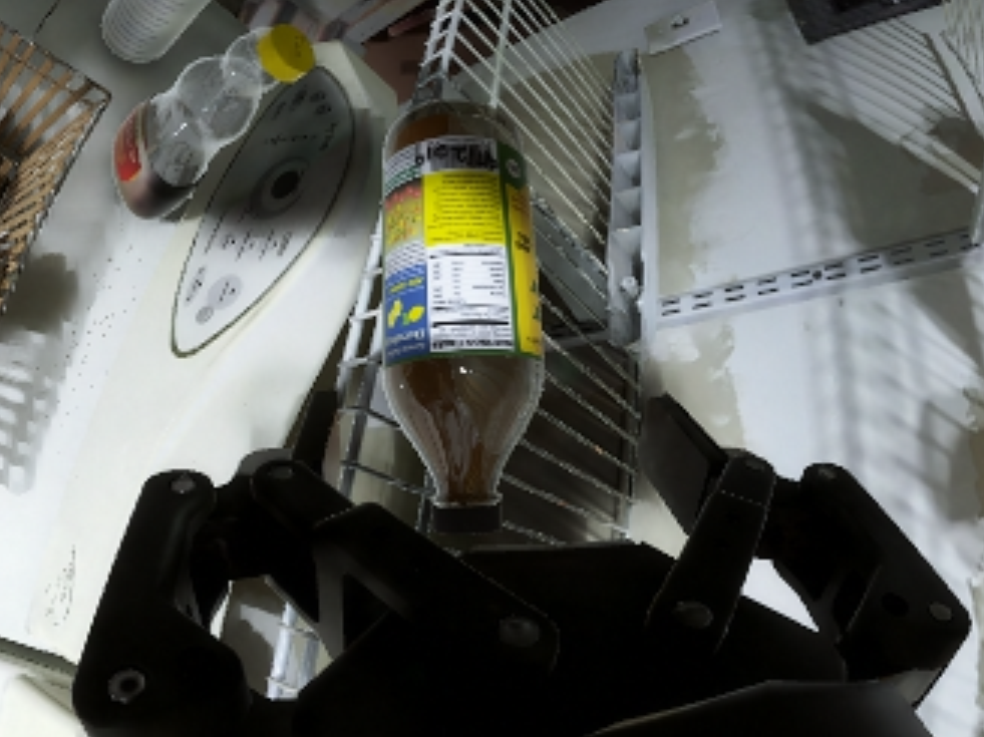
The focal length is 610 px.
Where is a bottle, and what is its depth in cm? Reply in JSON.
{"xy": [476, 302], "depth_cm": 23.3}
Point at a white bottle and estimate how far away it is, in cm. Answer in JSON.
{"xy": [139, 10], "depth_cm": 45.4}
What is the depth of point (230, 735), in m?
0.063
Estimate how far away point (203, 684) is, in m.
0.062
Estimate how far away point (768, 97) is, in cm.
55.4
